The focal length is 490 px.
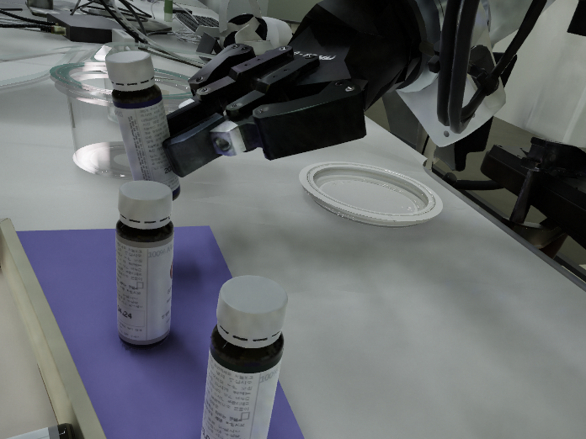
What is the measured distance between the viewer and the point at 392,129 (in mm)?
2128

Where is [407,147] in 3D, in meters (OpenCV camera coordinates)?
(0.153, -0.096, 0.651)

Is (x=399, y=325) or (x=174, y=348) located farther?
(x=399, y=325)

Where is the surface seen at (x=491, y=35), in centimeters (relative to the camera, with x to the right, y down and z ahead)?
(14.2, -13.1, 34.8)

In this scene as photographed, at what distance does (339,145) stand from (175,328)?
0.403 meters

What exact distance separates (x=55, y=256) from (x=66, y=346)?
0.118 metres

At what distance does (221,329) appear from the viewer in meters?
0.150

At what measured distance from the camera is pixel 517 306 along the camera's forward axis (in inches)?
12.67

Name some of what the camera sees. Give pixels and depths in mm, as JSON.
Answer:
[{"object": "round lid", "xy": [352, 182], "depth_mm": 487}, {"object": "white bottle", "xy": [149, 114], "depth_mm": 250}]

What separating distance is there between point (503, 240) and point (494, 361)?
183mm

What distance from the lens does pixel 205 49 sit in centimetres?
99.0

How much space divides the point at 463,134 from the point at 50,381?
0.289m

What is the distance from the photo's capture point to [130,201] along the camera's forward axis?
0.654 ft

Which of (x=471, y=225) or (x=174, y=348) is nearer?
(x=174, y=348)

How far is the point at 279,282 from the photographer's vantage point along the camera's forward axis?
30.5 cm

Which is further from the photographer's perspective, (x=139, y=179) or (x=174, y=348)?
(x=139, y=179)

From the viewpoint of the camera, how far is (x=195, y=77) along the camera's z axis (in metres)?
0.313

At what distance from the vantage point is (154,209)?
20.2 centimetres
